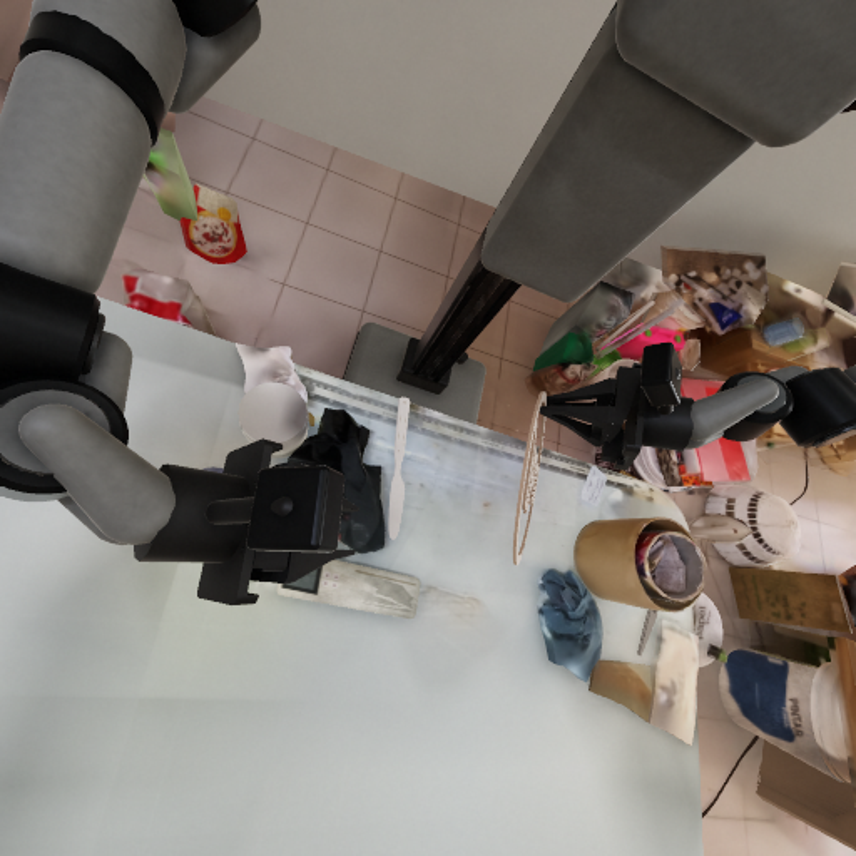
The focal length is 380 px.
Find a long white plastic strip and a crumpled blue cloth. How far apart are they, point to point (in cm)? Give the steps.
Long white plastic strip: pixel (402, 427), depth: about 52.1 cm
Crumpled blue cloth: pixel (564, 629), depth: about 48.8 cm
Gap across the image: about 33.5 cm
Depth gap = 52.1 - 48.8 = 3.3 cm
Distance = sqrt(gap across the image^2 + depth gap^2) = sqrt(33.5^2 + 3.3^2) = 33.7 cm
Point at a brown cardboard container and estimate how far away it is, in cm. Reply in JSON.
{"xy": [616, 552], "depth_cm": 48.0}
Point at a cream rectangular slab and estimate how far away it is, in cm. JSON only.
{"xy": [676, 686], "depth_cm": 52.4}
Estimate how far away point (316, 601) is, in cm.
42.2
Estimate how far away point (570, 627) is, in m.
0.486
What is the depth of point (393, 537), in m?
0.481
